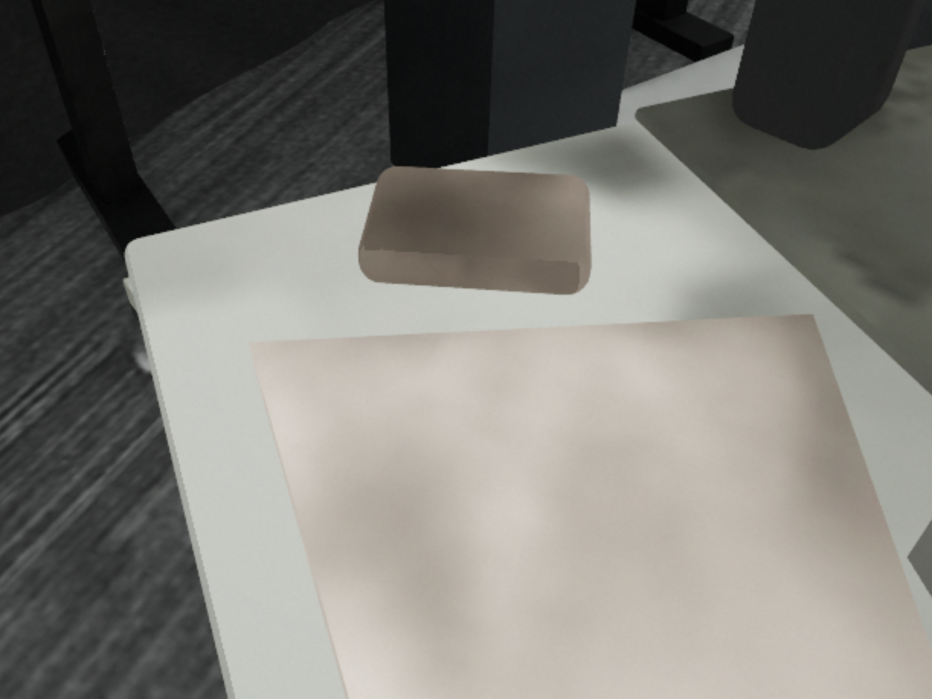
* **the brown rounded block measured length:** 48 mm
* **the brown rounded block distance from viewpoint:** 187 mm
